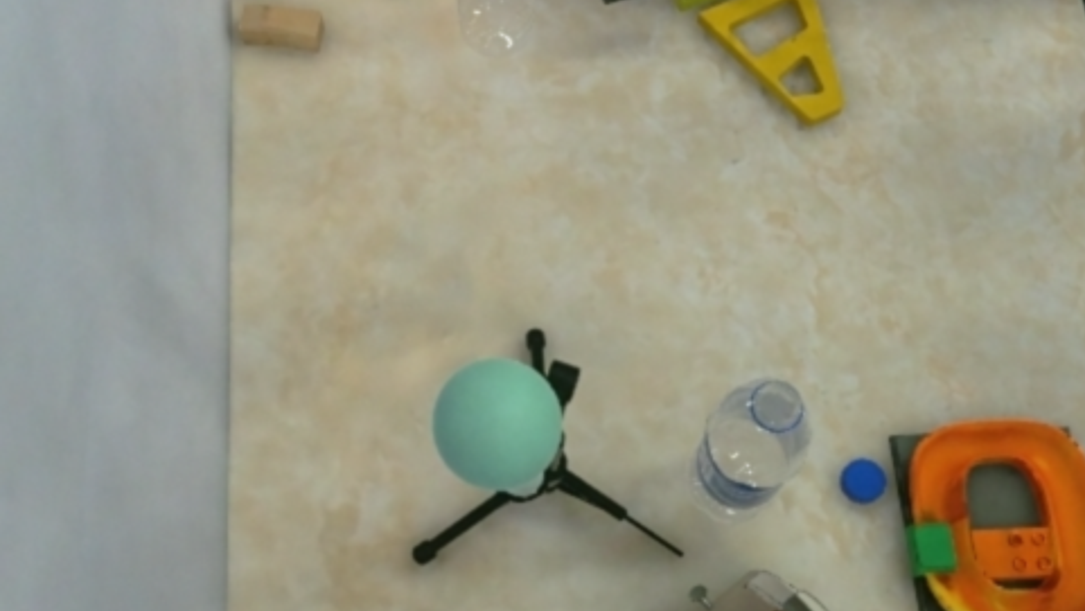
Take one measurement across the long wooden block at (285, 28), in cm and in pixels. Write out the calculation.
Actual size ≈ 6.9 cm
Edge pixels: (241, 24), (324, 32)
Size in pixels = sqrt((324 - 241)^2 + (32 - 24)^2) = 83 px
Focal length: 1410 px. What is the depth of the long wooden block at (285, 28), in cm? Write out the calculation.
Depth = focal length * actual size / size in pixels = 1410 * 6.9 / 83 = 117.2 cm
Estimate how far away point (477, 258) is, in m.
1.099
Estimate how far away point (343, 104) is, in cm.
116.3
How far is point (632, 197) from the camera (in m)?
1.113
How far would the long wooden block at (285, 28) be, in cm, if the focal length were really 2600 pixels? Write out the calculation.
Depth = focal length * actual size / size in pixels = 2600 * 6.9 / 83 = 216.1 cm
